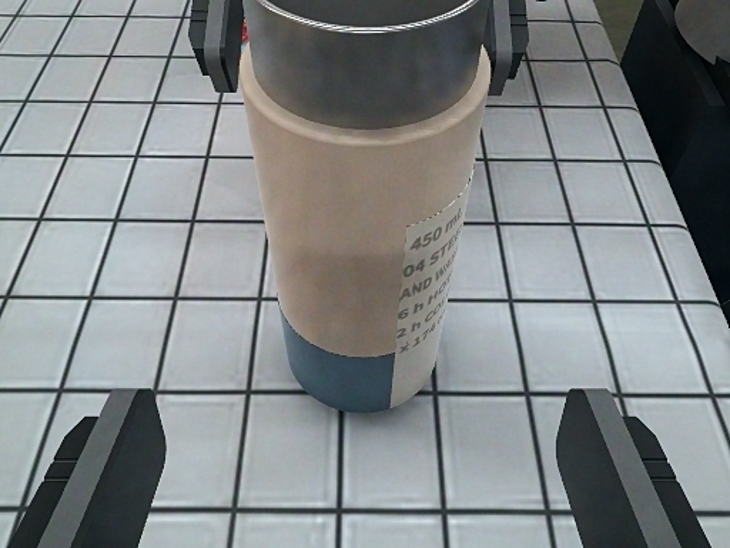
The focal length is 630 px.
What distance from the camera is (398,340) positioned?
0.210 metres

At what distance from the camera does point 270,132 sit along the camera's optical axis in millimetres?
149

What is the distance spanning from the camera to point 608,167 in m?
0.341

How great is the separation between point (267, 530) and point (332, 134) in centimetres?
15.1

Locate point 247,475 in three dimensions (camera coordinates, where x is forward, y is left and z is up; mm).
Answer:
(236, 44, -76)

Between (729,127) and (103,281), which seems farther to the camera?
(729,127)

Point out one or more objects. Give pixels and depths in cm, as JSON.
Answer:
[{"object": "beige canister", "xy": [341, 154], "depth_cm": 14.3}]

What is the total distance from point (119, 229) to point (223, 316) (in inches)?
3.08

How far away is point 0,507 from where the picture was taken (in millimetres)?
228

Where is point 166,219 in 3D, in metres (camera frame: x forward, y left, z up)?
(0.315, 0.100, 0.028)

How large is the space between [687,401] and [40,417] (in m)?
0.262

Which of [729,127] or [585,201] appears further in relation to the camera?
[729,127]

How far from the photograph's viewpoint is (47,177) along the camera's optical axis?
332mm

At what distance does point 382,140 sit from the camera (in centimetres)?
14.0

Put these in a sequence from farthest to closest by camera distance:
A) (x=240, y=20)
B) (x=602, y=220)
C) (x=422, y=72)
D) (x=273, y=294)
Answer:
(x=602, y=220) → (x=273, y=294) → (x=240, y=20) → (x=422, y=72)

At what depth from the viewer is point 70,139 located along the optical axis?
352 millimetres

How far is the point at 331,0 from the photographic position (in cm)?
17.1

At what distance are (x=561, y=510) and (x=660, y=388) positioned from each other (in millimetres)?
71
